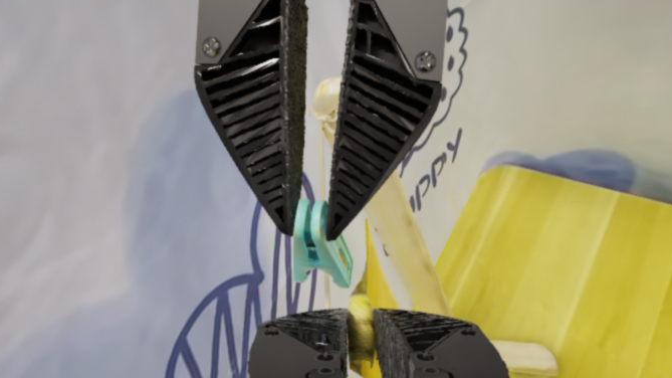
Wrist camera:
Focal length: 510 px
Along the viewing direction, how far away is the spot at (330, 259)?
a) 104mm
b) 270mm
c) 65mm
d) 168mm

d

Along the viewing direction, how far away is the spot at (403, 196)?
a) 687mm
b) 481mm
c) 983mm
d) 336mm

d

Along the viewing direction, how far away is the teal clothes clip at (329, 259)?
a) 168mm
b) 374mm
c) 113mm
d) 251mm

a

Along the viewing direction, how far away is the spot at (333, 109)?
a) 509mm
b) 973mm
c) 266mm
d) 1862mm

c

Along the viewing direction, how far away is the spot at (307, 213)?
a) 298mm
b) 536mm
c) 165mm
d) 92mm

c

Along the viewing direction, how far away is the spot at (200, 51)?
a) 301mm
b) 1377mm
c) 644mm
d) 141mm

d

